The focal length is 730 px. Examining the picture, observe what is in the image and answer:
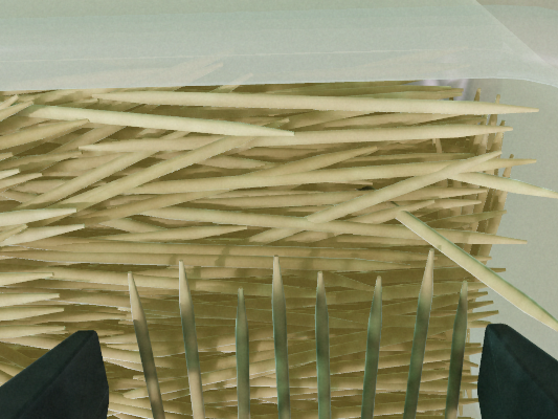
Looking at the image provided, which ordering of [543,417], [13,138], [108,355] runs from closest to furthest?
[543,417]
[13,138]
[108,355]

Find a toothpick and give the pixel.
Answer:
(156,410)

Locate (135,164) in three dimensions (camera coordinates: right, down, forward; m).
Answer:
(-0.023, -0.007, 0.117)

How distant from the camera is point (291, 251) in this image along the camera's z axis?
110mm

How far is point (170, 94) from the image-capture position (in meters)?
0.103

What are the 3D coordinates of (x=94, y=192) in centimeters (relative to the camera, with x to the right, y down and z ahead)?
(-2.7, -0.3, 10.6)

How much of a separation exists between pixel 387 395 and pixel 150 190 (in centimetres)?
6.4

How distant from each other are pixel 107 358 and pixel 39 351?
0.013 metres

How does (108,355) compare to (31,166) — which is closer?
(31,166)

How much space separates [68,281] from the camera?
0.119 meters

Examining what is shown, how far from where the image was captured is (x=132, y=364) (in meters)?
0.128

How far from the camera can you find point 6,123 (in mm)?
110

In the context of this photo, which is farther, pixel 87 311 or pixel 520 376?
pixel 87 311

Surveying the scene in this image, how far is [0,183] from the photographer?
10.9 centimetres

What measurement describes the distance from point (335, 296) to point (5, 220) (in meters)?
0.051

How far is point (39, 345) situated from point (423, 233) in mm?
68

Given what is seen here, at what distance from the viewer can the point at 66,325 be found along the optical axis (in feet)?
0.427

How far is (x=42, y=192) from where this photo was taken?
11.3 centimetres
